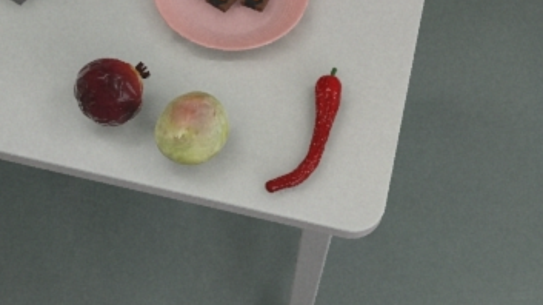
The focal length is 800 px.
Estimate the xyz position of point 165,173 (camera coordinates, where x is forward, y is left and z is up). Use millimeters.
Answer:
(908, 117, -23)

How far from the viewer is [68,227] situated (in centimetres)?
165.8

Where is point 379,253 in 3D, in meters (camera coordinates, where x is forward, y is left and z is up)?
(1.650, -0.224, -0.209)

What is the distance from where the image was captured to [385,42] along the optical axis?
100.4cm

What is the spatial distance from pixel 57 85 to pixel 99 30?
0.09 metres

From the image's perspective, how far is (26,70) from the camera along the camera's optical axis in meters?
0.96

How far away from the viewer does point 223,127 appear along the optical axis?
87.9 cm

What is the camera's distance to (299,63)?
3.227ft

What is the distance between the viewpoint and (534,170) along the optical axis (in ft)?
5.75

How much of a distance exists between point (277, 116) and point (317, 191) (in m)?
0.11

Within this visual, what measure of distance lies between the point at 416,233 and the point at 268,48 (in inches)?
31.70

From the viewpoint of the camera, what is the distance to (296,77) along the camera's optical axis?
38.34 inches

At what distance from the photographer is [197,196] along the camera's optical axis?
89.8 centimetres
